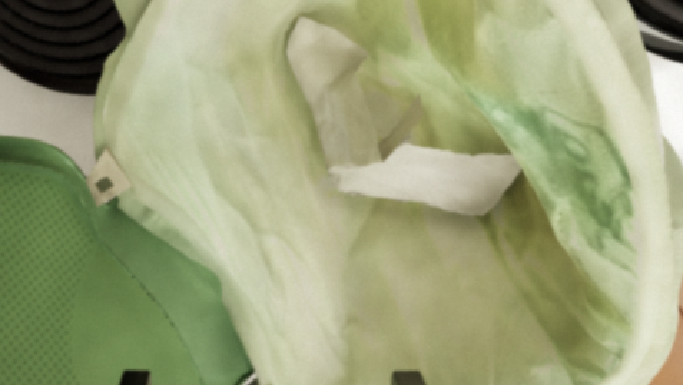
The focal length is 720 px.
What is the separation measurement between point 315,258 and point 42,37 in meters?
0.310

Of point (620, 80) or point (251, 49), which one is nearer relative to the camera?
point (620, 80)

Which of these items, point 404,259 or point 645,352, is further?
point 404,259

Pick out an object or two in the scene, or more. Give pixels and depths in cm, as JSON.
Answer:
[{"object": "white paper towel", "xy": [322, 49], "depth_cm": 43.0}]

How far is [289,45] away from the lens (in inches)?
17.38

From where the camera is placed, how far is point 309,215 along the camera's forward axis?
0.376 m

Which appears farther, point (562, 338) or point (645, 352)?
point (562, 338)

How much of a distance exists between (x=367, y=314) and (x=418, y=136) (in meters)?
0.132

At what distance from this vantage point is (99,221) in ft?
1.054

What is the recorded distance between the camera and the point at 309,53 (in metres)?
0.435

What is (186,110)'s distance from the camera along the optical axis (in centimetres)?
31.9

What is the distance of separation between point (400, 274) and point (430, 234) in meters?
0.038

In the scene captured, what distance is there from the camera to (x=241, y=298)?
13.29 inches

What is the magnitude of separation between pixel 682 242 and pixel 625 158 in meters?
0.058

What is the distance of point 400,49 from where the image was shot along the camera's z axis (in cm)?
42.4

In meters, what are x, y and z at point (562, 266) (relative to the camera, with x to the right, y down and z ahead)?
(0.115, 0.040, 0.402)

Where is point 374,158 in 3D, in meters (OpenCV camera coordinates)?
(0.015, -0.017, 0.370)

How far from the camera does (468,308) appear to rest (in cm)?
39.3
